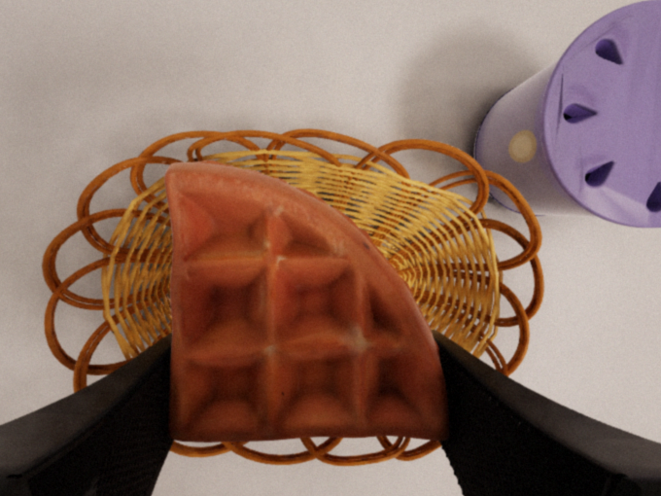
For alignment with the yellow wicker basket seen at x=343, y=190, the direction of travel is right.
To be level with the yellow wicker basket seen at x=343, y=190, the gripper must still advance 1.5 in.
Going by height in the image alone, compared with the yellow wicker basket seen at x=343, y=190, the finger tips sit lower.
